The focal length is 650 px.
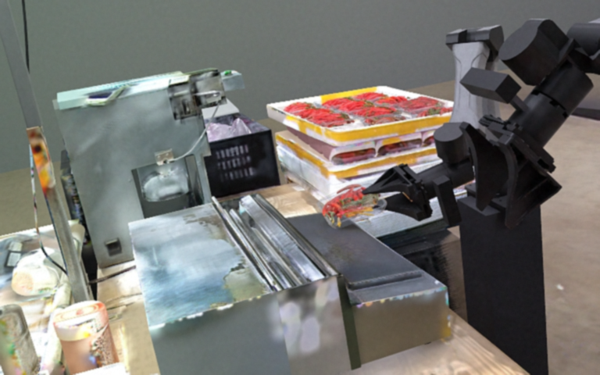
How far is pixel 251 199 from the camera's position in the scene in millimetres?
1337

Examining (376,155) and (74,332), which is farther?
(376,155)

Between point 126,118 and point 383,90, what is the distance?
1.131 meters

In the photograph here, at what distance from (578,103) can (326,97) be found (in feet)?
4.887

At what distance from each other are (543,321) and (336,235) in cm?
69.4

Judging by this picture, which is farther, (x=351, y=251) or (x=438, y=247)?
(x=438, y=247)

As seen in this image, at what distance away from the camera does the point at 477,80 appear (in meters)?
0.813

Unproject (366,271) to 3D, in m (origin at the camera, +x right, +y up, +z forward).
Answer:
(0.105, -0.133, 1.039)

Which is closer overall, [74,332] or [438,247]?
[74,332]

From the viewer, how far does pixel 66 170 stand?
1.822 m

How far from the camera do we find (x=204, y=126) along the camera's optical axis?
1.530 m

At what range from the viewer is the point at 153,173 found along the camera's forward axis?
155.6 cm

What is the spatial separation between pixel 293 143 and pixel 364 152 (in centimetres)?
38.1

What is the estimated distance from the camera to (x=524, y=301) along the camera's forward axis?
1.577m

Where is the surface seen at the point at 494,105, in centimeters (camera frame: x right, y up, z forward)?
(42.5, 17.9, 143.3)

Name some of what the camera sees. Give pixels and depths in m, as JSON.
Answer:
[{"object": "chili tray", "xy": [359, 209], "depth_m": 1.243}, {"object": "grey machine", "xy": [132, 127], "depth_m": 1.477}]

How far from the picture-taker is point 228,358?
0.903 metres

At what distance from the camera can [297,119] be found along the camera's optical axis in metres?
1.930
